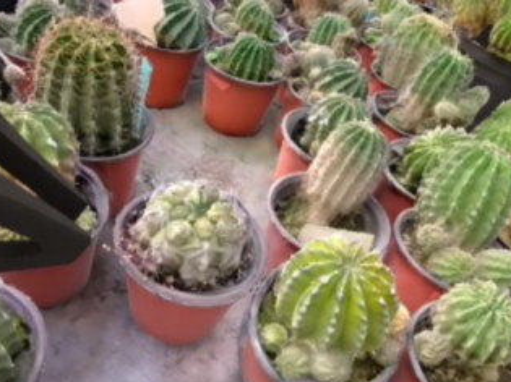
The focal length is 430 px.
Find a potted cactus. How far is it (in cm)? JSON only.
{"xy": [167, 219], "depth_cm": 30.3}
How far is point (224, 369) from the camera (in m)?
0.368
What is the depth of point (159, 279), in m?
0.305
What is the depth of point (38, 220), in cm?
12.5
